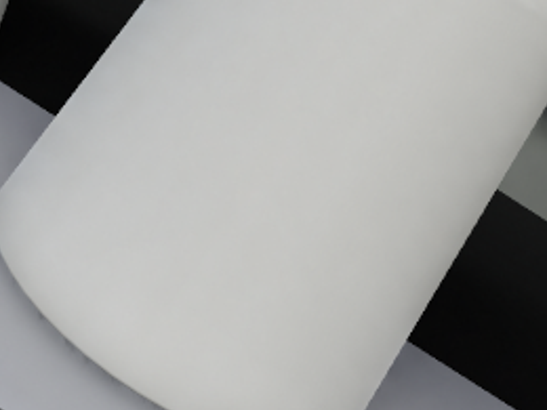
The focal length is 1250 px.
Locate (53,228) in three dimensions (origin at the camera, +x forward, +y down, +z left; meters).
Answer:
(0.202, 0.004, 0.036)

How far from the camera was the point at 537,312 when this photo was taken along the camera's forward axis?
1.201 feet

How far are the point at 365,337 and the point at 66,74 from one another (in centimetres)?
13.3

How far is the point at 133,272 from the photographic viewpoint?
7.66 inches

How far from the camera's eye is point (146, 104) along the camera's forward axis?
0.643 ft

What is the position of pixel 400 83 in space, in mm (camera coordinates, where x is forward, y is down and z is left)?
(185, -18, -19)

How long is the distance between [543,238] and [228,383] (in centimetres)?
27.0

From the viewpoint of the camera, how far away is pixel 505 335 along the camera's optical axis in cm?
33.2

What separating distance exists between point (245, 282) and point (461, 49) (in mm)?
48

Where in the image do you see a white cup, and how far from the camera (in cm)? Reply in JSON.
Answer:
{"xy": [352, 110], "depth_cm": 18.6}

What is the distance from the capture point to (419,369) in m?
0.28

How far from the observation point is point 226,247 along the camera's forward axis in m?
0.19

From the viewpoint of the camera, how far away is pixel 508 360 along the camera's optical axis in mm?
316

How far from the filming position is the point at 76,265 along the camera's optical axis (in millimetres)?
198

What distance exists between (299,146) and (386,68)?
0.02 m
